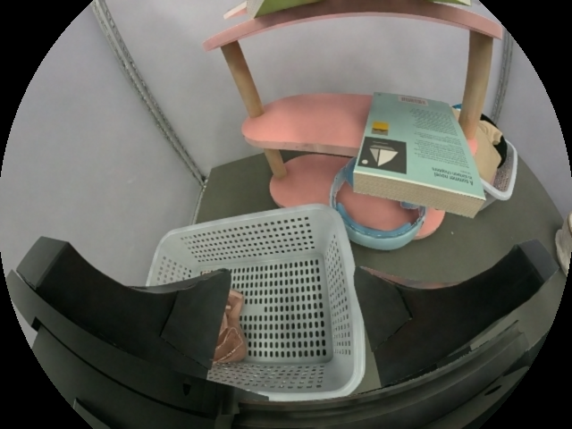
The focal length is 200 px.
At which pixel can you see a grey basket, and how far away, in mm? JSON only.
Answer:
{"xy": [329, 222], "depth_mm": 291}

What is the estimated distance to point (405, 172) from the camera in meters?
0.147

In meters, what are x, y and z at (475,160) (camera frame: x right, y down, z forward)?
(0.386, -0.110, 0.261)

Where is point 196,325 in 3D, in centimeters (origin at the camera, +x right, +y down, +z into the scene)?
(-4.1, 5.1, 7.4)

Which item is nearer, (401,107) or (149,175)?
(401,107)

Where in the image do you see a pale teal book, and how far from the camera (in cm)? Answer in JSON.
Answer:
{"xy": [408, 161], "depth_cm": 15.3}

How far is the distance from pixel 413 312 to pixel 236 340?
0.999ft

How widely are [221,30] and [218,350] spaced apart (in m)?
0.651

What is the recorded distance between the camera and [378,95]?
24.4 cm

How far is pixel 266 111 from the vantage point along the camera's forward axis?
0.348 m

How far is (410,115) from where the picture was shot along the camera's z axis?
7.67 inches

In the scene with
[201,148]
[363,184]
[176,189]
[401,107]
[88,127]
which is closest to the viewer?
[363,184]

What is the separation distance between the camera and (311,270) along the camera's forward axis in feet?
1.131

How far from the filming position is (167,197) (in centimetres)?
49.0

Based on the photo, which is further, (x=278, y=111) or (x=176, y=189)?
(x=176, y=189)

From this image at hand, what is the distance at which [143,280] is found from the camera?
0.350 metres

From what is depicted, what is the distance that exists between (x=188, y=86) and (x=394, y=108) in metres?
0.491

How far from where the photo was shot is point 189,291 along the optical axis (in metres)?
0.073

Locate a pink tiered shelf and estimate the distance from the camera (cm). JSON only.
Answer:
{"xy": [325, 119], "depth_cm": 27.5}

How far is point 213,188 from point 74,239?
1.353 feet
